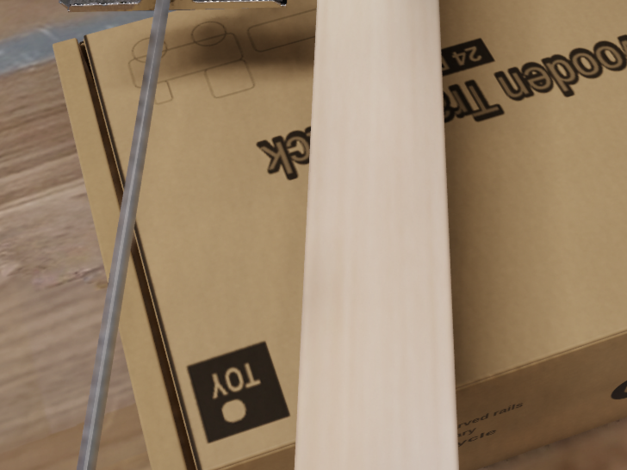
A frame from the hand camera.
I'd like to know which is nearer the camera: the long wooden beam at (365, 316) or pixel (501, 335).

the long wooden beam at (365, 316)

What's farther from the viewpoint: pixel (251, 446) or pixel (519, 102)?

pixel (519, 102)

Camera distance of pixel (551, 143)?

24.1cm

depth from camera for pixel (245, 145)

24.8cm

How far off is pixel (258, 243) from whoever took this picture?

22.9cm

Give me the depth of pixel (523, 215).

22.8cm

